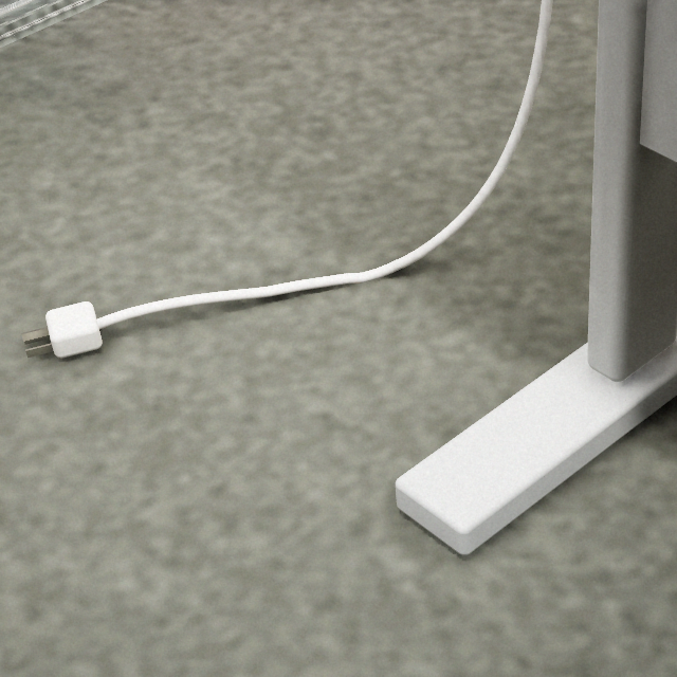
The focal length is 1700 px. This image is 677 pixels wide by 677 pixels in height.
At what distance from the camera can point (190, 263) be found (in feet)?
3.992

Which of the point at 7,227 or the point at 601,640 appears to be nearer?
the point at 601,640

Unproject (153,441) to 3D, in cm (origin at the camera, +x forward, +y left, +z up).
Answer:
(108.2, 11.7, -6.6)

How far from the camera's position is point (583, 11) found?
4.719ft

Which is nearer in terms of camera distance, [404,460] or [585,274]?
[404,460]

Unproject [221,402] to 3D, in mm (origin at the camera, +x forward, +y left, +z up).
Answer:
(1105, 76, -42)

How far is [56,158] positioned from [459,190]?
320 mm

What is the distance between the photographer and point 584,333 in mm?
1130

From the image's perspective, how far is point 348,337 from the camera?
45.03 inches

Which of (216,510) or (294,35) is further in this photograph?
(294,35)

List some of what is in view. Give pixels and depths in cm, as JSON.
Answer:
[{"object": "white power cord", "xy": [69, 336], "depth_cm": 113.4}]

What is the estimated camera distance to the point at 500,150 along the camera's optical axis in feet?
4.246

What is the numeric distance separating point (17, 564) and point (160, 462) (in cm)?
11.2

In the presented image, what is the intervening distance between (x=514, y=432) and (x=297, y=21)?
22.13 inches

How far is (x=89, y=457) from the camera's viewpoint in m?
1.075

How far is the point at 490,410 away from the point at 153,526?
225 mm

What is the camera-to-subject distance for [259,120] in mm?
1349

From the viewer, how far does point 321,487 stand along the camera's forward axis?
1041mm
